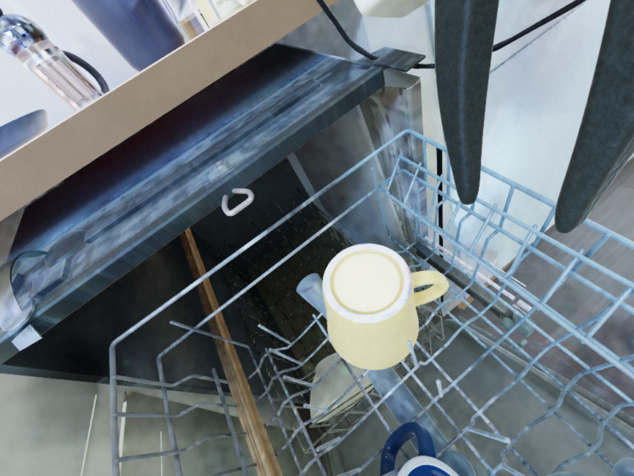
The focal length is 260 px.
how far apart the dishwasher rack at (392, 391) and the glass french press at (34, 59)
Round it. Somewhere around 80 cm.
how far apart the surface at (234, 264) and the yellow mug at (383, 277)
Round it. Somewhere around 79 cm.
how far apart the light brown bar at (265, 459) and the surface at (296, 26)
Round it. Somewhere around 43 cm.
how far apart the surface at (225, 445) and the surface at (632, 292)
Round it. Somewhere around 58 cm.
how far apart the surface at (526, 43) and the surface at (458, 28)
Round it. Somewhere around 44 cm.
Distance of the dishwasher rack at (392, 391) from the lens? Round it. 26 cm, roughly.
When you look at this picture and think about how far things are from the camera, which would you say is nearer, the glass french press at (34, 59) or the yellow mug at (383, 277)? Closer: the yellow mug
